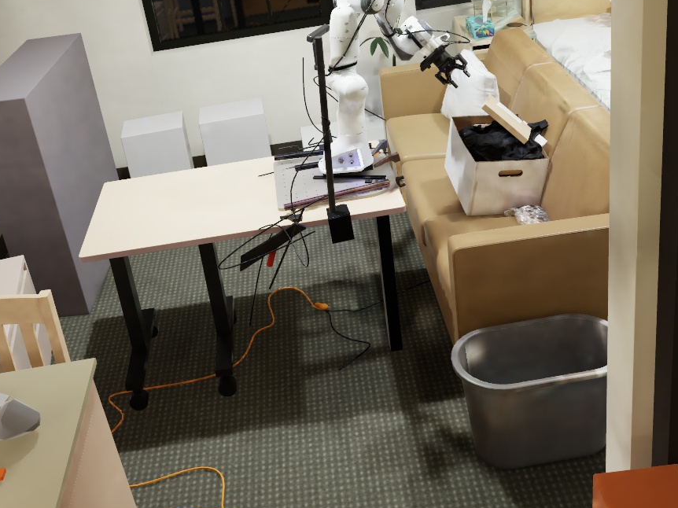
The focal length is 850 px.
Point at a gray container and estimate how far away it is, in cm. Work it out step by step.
Location: (520, 392)
Edge pixels: (526, 320), (550, 462)
Size in the image = √((550 − 526)² + (462 − 320)²) = 144 px
Actual size ≈ 48.9 cm
Distance from the camera = focal length × actual size ÷ size in the image = 850 × 48.9 ÷ 144 = 288.6 cm
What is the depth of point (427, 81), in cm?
465.0
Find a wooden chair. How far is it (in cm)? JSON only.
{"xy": [55, 332], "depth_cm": 238.8}
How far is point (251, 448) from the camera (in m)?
3.22
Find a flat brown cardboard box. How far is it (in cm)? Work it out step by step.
Location: (514, 127)
Edge pixels: (485, 100), (529, 137)
Size in the image = √((529 − 485)² + (137 − 100)²) = 57 px
Actual size ≈ 23.8 cm
Distance from the camera = focal length × actual size ÷ size in the image = 850 × 23.8 ÷ 57 = 354.9 cm
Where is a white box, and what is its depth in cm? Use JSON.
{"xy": [492, 190], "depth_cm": 355.0}
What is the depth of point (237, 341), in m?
3.83
